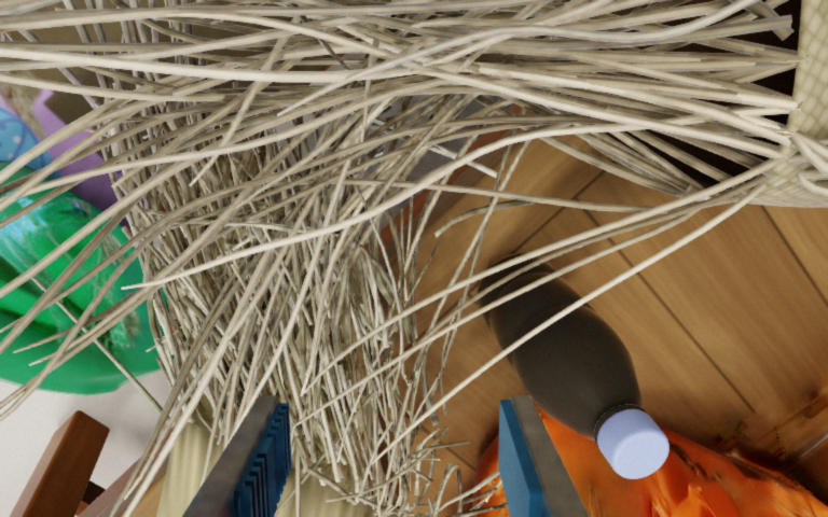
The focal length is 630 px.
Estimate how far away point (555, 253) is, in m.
0.336
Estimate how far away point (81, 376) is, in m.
0.572
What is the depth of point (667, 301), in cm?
55.3
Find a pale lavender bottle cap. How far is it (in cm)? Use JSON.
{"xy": [632, 457], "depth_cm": 32.9}
